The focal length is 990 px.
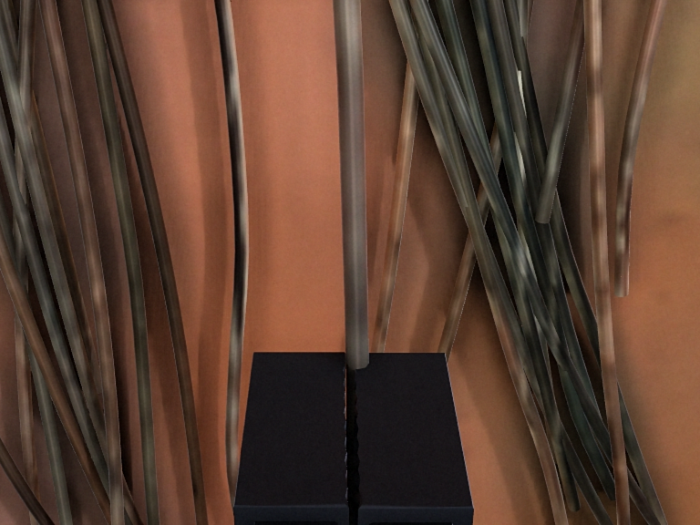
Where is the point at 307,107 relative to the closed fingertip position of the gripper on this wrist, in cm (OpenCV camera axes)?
(-0.5, -3.3, 3.3)

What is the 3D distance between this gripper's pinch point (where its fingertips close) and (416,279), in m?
0.047

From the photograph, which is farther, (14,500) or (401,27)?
(14,500)

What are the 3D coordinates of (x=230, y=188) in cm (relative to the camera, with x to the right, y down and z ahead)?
(-1.6, -1.0, 13.1)

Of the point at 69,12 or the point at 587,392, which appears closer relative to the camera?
the point at 69,12

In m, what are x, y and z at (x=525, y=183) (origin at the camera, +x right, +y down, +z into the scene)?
(0.022, -0.010, 0.126)

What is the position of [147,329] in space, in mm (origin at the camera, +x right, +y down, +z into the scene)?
(-29, 10, 141)

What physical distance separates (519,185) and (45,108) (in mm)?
61

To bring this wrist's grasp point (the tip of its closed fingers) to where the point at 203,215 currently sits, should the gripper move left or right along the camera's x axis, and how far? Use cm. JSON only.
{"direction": "left", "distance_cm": 1.9}

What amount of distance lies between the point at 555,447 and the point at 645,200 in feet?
0.127

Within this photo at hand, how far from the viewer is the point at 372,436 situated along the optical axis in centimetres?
7.4

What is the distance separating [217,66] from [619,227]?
0.055 metres

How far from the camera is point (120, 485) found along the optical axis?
14.5 centimetres

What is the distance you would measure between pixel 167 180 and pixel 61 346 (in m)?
0.029

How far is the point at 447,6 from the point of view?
0.115 metres

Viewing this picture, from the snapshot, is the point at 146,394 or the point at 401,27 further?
the point at 146,394

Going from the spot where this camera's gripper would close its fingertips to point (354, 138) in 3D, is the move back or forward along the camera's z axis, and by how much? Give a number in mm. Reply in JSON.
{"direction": "back", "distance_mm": 20}

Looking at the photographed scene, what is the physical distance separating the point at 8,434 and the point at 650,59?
0.105 metres

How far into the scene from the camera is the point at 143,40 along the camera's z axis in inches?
4.78

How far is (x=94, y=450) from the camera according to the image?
5.72 inches

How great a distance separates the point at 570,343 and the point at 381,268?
2.8cm

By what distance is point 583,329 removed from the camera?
0.142m

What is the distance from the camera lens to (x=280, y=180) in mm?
130

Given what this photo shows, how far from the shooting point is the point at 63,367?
5.46 inches

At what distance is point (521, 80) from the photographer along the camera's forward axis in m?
0.119
